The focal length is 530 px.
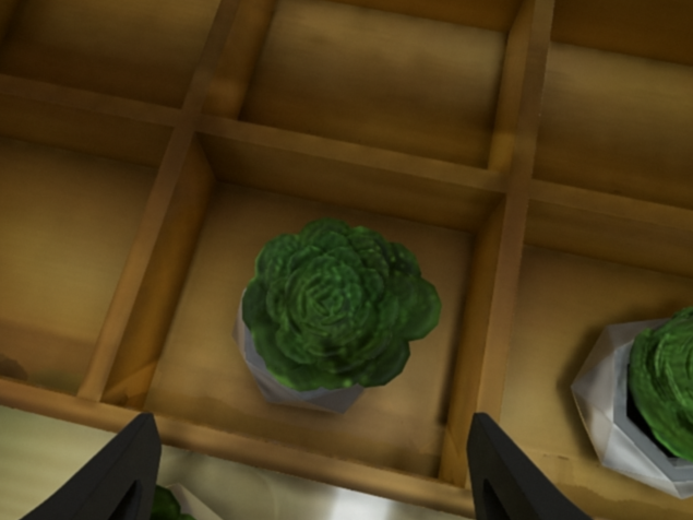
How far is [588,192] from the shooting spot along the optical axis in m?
0.207

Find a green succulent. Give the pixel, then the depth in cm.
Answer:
(346, 303), 18.0 cm

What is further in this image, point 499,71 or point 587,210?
point 499,71

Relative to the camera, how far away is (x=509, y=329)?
18.8 centimetres

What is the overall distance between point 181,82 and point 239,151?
78 mm

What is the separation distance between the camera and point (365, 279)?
0.186 m

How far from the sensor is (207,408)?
0.218m

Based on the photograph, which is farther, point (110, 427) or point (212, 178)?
point (212, 178)

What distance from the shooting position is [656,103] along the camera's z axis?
0.894 ft

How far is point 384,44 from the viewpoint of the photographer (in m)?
0.280

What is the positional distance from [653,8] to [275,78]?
7.10 inches

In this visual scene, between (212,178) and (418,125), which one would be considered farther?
(418,125)

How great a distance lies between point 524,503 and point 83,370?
0.191 metres

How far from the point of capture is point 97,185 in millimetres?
250

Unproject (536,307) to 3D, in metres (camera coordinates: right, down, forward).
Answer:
(0.084, 0.021, 0.237)

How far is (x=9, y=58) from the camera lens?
27.1 cm

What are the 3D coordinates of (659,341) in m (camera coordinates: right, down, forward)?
(0.111, 0.029, 0.192)

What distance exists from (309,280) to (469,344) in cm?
7.3
